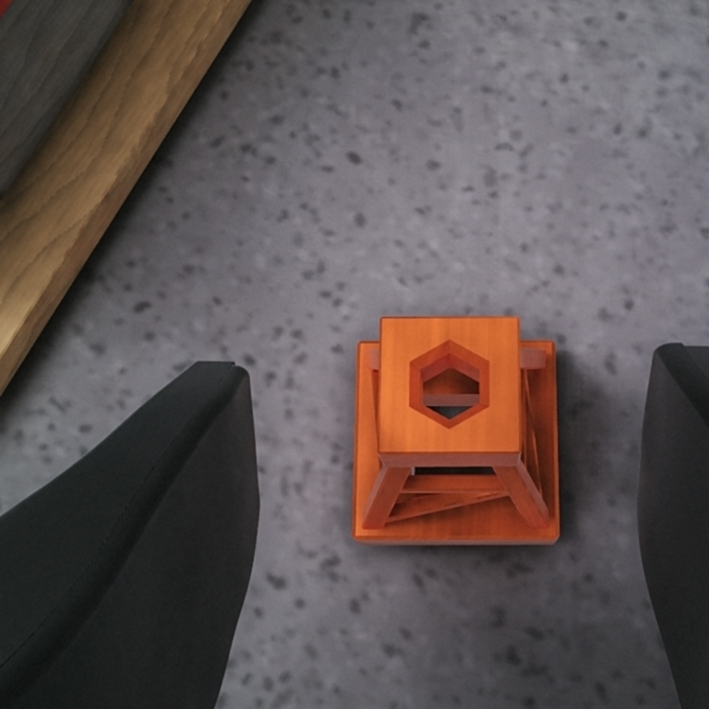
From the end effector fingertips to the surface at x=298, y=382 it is 60 mm.
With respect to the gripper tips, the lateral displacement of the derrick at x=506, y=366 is 6 mm right.
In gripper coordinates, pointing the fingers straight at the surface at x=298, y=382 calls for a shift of 26 mm left and 25 mm down.
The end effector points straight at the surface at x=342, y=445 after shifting 18 mm left and 32 mm down.
